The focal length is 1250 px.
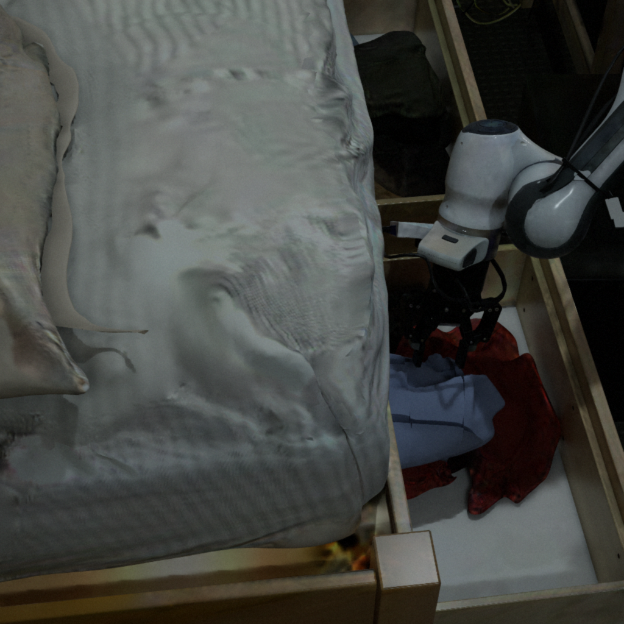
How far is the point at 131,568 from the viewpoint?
1371 millimetres

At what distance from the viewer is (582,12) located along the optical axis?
339.6 centimetres

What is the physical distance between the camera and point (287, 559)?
1.378m

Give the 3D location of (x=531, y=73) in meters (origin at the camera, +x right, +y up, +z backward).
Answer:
(0.569, 0.620, -3.244)

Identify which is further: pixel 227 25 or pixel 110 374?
pixel 227 25

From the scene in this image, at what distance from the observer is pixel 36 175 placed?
4.383ft

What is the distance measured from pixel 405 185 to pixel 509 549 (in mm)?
677

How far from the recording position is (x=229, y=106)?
4.768 ft

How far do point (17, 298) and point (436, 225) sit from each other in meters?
0.647

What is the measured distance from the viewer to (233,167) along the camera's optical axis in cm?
139.2

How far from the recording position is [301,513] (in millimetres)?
1315

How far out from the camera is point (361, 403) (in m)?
1.266

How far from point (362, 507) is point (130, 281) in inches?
14.87

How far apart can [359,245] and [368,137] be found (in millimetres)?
247

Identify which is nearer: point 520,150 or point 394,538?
point 394,538

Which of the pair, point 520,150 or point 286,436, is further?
point 520,150

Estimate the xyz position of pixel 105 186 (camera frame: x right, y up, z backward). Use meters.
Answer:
(-0.228, 0.139, -1.376)
